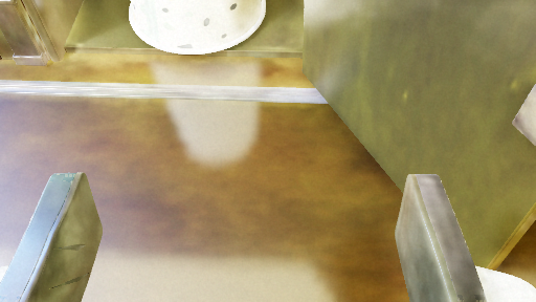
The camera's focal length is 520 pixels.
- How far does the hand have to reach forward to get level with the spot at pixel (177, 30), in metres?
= 0.182
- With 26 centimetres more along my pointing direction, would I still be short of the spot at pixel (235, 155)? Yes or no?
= No
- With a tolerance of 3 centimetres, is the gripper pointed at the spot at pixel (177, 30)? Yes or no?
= No
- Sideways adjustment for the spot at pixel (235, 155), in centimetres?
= 1.3 left
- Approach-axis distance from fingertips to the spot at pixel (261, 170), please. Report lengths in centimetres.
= 10.8
